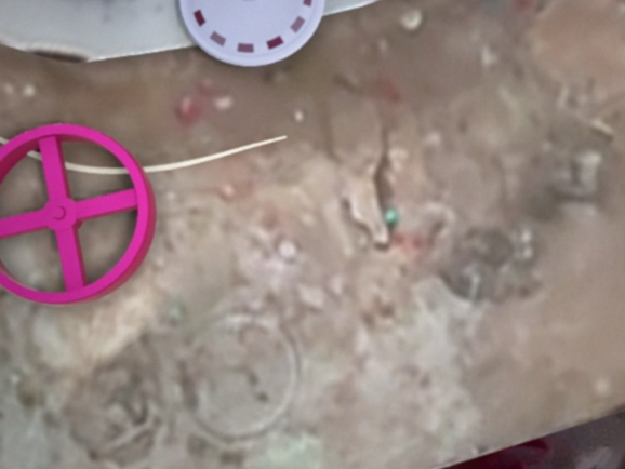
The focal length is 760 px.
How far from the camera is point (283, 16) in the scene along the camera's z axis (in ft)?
0.918

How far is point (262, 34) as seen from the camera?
11.00 inches

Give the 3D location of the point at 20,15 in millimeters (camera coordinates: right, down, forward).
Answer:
(-98, -74, 276)

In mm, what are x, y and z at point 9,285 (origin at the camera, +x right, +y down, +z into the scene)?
(-104, 18, 272)

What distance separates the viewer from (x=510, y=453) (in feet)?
2.378

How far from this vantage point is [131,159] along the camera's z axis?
0.276 metres

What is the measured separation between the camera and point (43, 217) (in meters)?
0.277

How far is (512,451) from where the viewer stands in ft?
2.378

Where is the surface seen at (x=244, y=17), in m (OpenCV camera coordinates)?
(-0.023, -0.076, 0.279)

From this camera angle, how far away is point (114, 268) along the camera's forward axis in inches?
10.61

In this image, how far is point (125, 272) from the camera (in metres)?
0.270

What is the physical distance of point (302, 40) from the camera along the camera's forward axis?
0.279 meters
